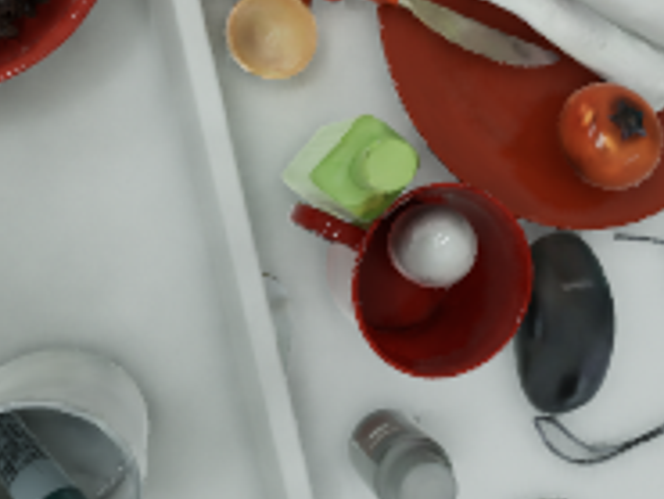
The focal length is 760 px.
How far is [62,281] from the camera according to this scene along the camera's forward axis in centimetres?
39.6

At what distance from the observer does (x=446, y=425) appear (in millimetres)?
447

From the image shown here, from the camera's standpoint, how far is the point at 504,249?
1.239 ft

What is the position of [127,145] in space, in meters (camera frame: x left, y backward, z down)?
(0.096, -0.395, -0.054)

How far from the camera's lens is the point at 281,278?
0.421 m

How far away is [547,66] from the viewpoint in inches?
17.10

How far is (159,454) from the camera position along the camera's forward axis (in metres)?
0.412

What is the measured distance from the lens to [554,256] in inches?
16.43

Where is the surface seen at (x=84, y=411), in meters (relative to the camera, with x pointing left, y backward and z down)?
(0.086, -0.308, 0.057)

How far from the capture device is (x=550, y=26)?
0.397 meters

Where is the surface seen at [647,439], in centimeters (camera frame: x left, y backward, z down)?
(-20.3, -46.6, 12.0)

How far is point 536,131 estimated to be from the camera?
436 millimetres
